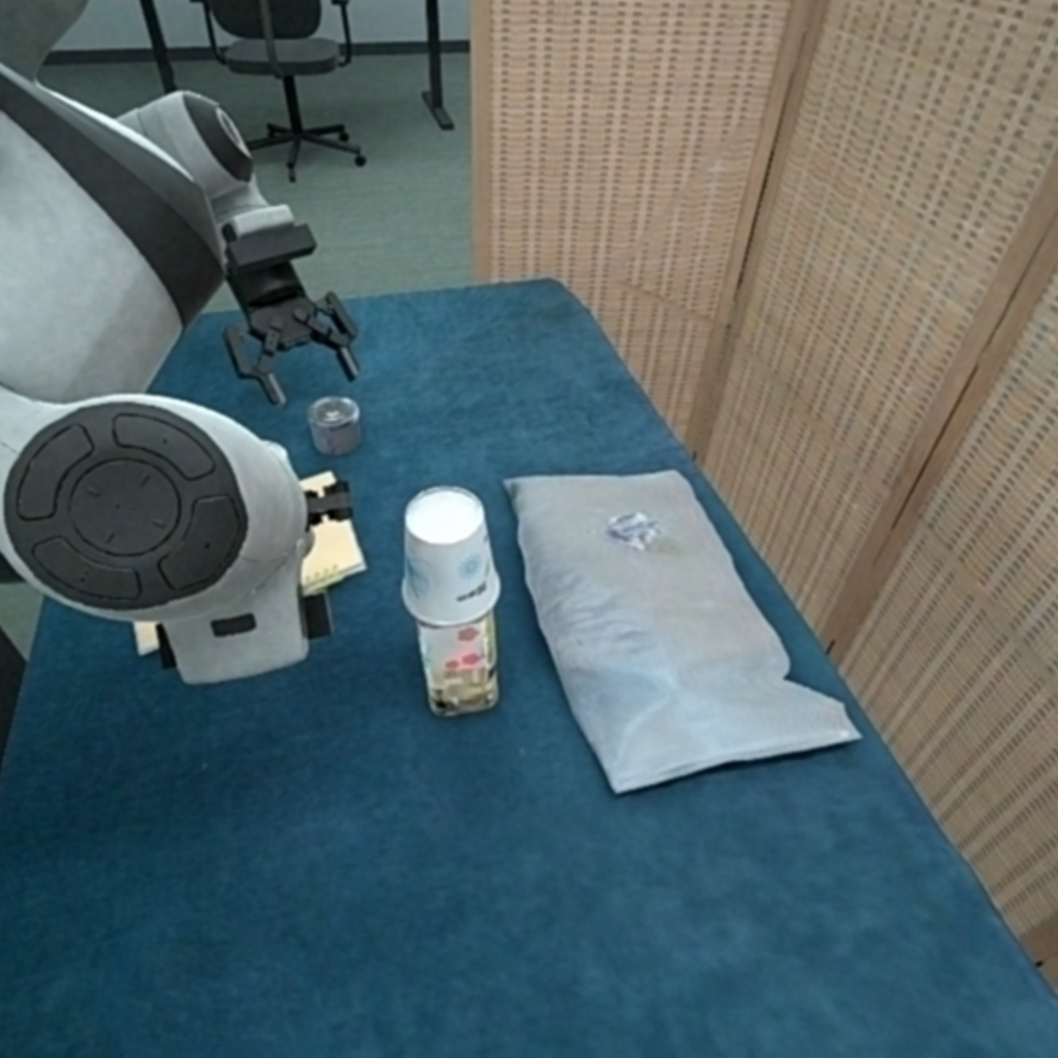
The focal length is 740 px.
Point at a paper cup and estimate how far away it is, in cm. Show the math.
Location: (440, 536)
Edge pixels: (450, 488), (450, 626)
Apparent size = 626 − 488 = 138 px
Physical size ≈ 10.0 cm
Distance from the camera = focal length × physical size ÷ apparent size = 740 × 10.0 ÷ 138 = 53.6 cm
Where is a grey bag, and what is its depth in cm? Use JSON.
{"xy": [710, 659], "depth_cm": 63.6}
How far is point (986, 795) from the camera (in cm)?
99.2
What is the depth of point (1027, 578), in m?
0.879
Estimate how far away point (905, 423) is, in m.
1.040
